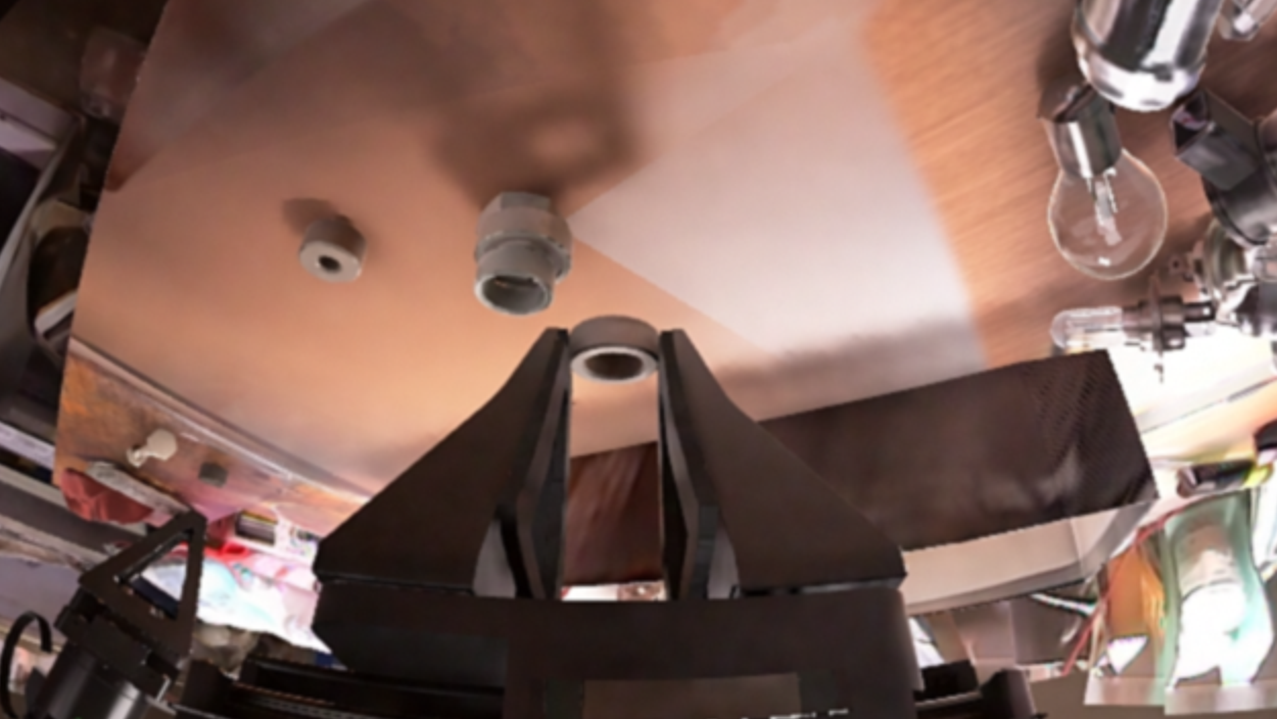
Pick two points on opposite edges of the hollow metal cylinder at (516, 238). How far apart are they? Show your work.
True span ≈ 2.1 cm
Edges: (478, 230), (572, 251)
Span in the image = sqrt((572 - 478)^2 + (251 - 230)^2) = 96 px
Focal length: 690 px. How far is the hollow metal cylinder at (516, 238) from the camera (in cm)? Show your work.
Distance from the camera = focal length * true span / span in the image = 690 * 2.1 / 96 = 15.1 cm
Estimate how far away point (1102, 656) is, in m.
0.43
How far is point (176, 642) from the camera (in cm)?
25.6
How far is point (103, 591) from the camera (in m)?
0.24
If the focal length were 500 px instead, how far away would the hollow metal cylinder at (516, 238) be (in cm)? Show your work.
Distance from the camera = focal length * true span / span in the image = 500 * 2.1 / 96 = 10.9 cm
